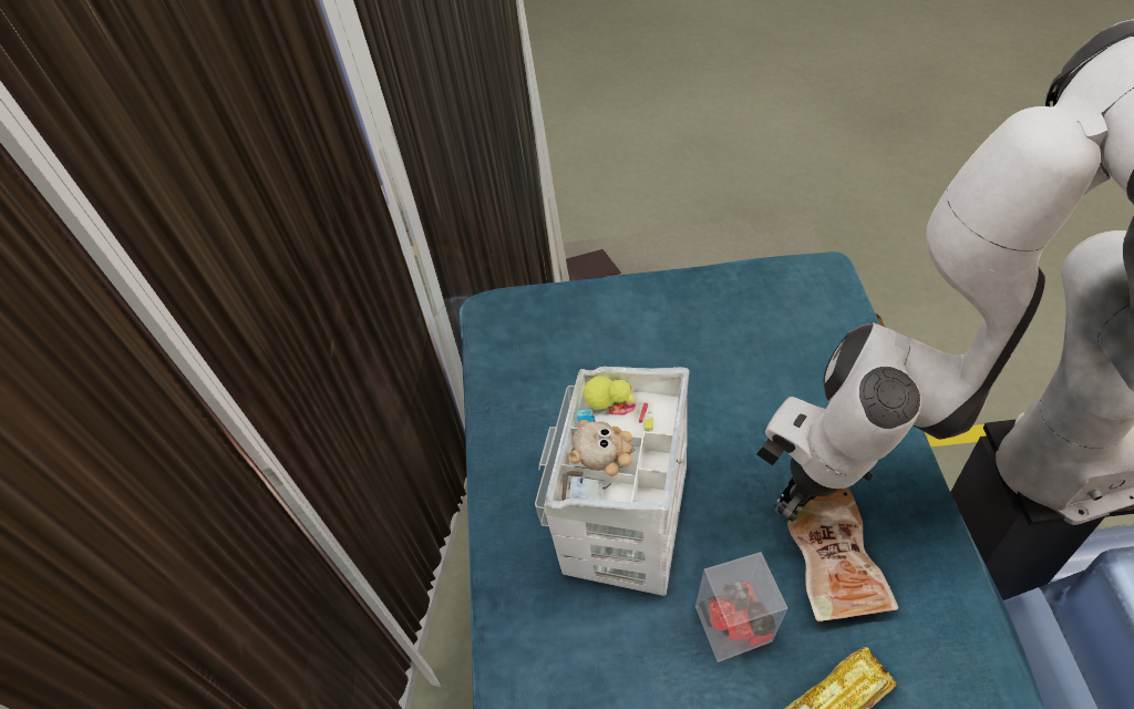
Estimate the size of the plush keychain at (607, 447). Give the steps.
Physical size ≈ 7.5 cm
Opposite edges: (572, 438), (629, 454)
Size in the image = sqrt((629 - 572)^2 + (454 - 438)^2) = 59 px
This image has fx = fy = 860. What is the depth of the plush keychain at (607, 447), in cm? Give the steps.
Distance from the camera = focal length * physical size / size in the image = 860 * 7.5 / 59 = 109.3 cm
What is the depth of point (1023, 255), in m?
0.836
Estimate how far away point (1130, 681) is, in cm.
113.2
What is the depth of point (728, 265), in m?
1.592
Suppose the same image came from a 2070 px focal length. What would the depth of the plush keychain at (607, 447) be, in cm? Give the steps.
Distance from the camera = focal length * physical size / size in the image = 2070 * 7.5 / 59 = 263.1 cm
